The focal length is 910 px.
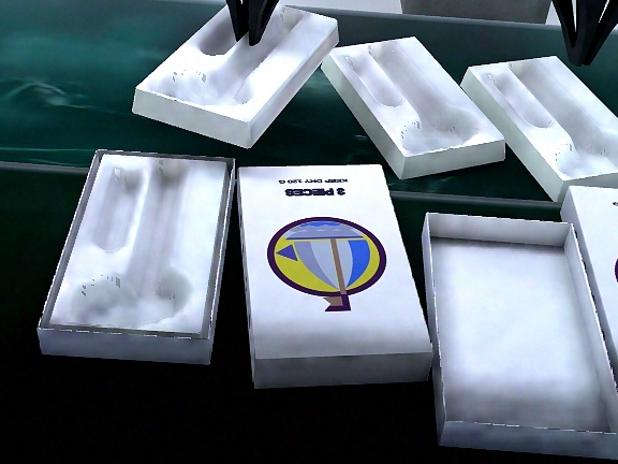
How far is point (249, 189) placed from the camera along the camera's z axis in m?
0.67

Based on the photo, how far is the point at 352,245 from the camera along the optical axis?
0.63m

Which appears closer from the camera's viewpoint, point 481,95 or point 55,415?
point 55,415

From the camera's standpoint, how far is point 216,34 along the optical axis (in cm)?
75.6

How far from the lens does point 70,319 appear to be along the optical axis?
578 millimetres

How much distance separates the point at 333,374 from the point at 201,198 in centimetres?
17.6

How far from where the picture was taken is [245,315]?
611 millimetres

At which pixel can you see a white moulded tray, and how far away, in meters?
[210,62], 0.714 meters

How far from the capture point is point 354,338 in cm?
56.4

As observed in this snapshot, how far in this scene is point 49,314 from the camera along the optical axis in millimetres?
582

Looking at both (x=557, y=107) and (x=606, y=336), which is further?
(x=557, y=107)

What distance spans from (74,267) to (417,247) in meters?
0.25

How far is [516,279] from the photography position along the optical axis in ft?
2.13

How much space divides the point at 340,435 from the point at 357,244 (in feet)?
0.47

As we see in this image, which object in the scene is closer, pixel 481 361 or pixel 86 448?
pixel 86 448

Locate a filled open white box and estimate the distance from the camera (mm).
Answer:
[56,339], 563 mm

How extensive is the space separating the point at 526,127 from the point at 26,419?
1.564 feet

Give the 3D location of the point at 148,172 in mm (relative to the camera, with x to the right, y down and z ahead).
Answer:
(-120, -45, 681)

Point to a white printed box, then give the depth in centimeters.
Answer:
[318, 265], 61.0 centimeters

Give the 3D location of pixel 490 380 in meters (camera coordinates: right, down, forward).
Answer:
(0.115, 0.094, 0.579)
